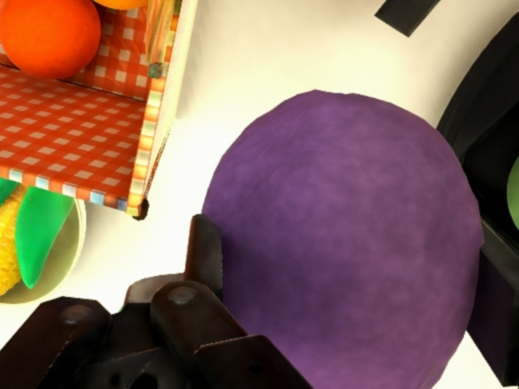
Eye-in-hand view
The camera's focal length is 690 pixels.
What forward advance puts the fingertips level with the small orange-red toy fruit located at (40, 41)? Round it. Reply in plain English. In the gripper's forward direction, the gap from the tips to the small orange-red toy fruit located at (40, 41) measures 5 in.
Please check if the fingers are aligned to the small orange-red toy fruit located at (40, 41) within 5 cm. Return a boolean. false
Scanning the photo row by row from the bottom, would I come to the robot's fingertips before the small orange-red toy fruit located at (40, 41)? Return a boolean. True.
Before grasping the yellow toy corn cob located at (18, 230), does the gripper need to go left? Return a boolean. true
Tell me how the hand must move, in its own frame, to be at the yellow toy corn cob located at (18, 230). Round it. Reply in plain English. In the tool frame, the offset from the fingertips to the yellow toy corn cob located at (18, 230) is 5 in left, 2 in down and 5 in forward.
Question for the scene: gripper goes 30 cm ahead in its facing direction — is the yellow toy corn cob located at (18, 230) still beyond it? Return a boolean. false
